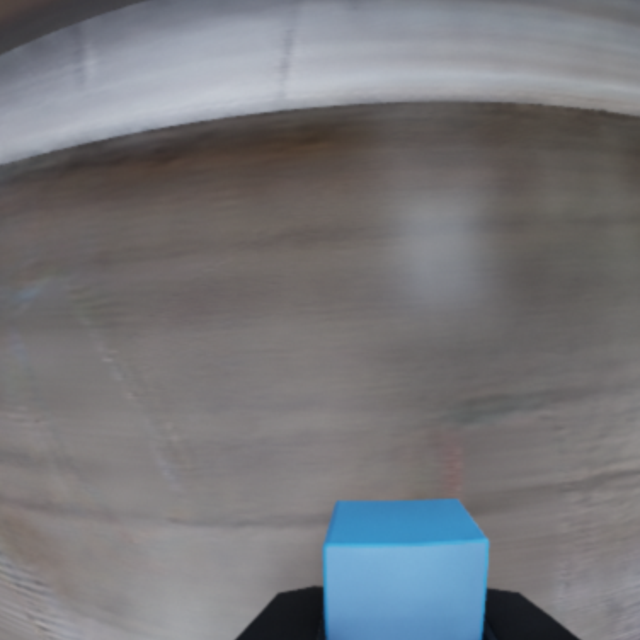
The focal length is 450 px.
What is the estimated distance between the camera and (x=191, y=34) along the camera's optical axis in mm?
140

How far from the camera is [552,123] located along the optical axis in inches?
6.00

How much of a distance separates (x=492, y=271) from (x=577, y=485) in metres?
0.085

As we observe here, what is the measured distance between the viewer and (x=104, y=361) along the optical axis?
0.163 meters

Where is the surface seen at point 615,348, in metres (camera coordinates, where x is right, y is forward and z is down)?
(0.108, 0.139, 0.011)

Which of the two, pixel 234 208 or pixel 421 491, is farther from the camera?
pixel 234 208

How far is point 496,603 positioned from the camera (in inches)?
2.88

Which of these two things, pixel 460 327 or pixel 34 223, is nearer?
pixel 460 327

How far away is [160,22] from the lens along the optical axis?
0.134 m

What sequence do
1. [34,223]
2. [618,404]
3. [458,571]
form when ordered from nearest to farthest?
1. [458,571]
2. [618,404]
3. [34,223]

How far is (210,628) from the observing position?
0.476 ft

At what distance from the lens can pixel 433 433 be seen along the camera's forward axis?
145 millimetres

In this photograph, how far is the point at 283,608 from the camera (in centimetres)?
7.5

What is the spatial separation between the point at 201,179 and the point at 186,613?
171mm

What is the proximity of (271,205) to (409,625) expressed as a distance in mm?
140

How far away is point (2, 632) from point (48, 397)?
5.64 inches

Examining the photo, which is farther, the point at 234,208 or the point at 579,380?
the point at 234,208

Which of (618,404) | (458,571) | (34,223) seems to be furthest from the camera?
(34,223)

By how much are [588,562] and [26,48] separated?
305mm

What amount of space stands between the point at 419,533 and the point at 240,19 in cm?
16.5

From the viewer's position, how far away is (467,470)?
14.1 centimetres

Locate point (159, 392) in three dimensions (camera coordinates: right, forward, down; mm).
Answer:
(-60, 159, 27)

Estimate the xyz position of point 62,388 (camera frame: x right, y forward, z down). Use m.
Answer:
(-0.107, 0.164, 0.029)
